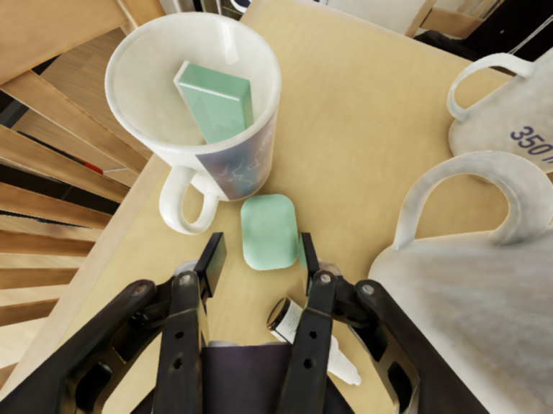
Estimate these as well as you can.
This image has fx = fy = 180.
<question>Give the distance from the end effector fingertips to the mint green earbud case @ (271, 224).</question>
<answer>1.3 cm</answer>
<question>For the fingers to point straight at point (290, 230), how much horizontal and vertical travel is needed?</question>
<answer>2.1 cm right, then 0.4 cm up</answer>
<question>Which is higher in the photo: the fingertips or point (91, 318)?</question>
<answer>the fingertips</answer>
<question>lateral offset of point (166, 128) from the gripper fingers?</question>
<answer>6.3 cm left</answer>
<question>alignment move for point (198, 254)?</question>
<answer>5.5 cm left, then 2.1 cm down</answer>
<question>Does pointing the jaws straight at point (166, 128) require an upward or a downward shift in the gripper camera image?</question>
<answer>up</answer>
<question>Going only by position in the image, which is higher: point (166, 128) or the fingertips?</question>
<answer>point (166, 128)</answer>
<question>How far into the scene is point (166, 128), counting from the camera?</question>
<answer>12.1 cm</answer>
